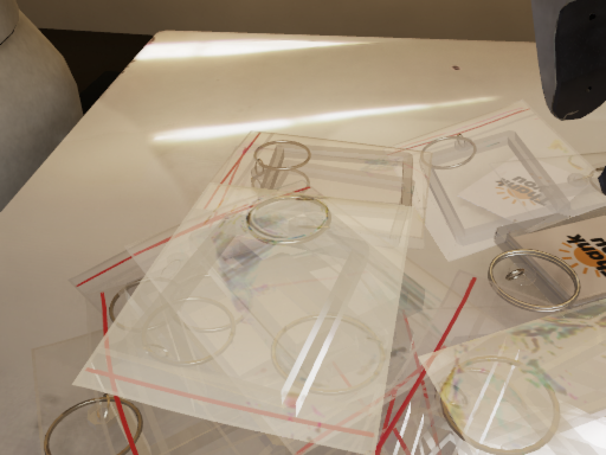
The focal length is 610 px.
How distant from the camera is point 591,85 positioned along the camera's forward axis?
17.9cm

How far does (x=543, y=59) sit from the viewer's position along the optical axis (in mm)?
177

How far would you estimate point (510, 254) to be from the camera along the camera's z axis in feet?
0.696

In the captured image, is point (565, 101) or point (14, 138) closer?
point (565, 101)

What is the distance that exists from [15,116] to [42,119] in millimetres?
24

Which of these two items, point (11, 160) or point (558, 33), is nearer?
point (558, 33)

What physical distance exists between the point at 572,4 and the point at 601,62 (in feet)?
0.073

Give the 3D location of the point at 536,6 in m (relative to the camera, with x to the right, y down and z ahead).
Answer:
(0.066, -0.062, 0.172)

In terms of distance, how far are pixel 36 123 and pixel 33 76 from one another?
33 mm

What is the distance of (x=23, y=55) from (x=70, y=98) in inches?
2.13

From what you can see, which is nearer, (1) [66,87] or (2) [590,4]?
(2) [590,4]

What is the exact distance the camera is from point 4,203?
0.409 m

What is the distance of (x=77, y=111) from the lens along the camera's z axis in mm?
486

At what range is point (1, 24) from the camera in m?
0.403

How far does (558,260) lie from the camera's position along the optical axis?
20.5 centimetres

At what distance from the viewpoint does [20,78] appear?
1.354 feet

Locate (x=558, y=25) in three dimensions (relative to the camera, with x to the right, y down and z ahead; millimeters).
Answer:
(69, -55, 166)
